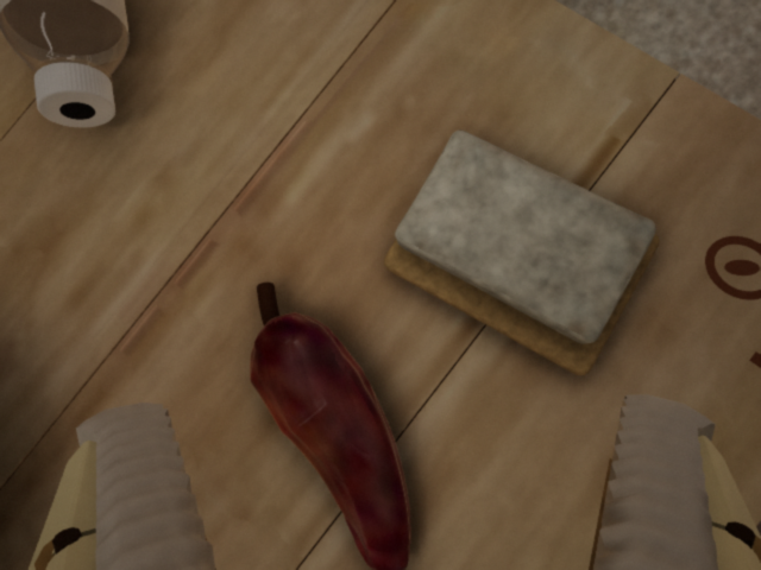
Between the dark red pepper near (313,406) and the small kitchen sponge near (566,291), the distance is 12.7 centimeters.
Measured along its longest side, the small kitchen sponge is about 11.2 centimeters.
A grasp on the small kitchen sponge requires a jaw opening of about 7.8 centimeters.
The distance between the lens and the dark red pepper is 23.4 centimeters.
